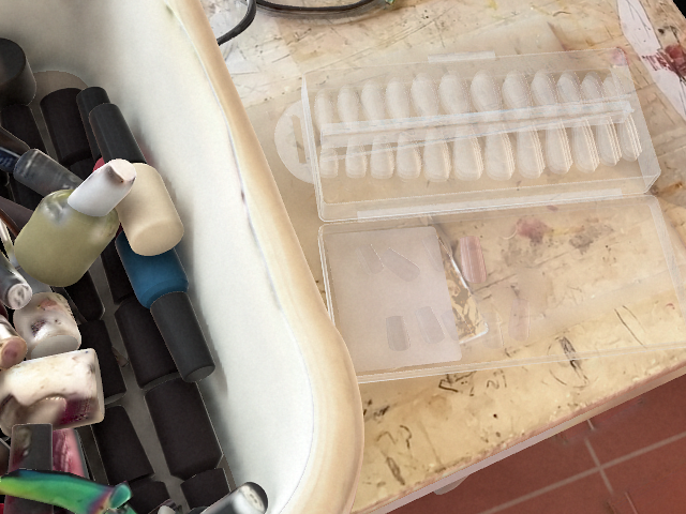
camera to the blue polish bottle near <184, 341> distance pls
Give it in centimeters. Answer in a sentence.
Along the camera's viewing axis, the blue polish bottle near <184, 341> is 40.4 cm out.
If I'm looking through this camera, how far away is the false nail near <611, 136> (centimeters)? Answer in a sentence.
Measured from the camera, the false nail near <611, 136> is 49.0 cm away.
How far is the spot at pixel <1, 222> from where the picture was taken (centimeters)? Answer in a sentence.
The spot at pixel <1, 222> has a depth from the camera of 41.7 cm.
From the viewpoint of this shot, is the spot at pixel <333, 483> under 20 cm away? Return a boolean.
false
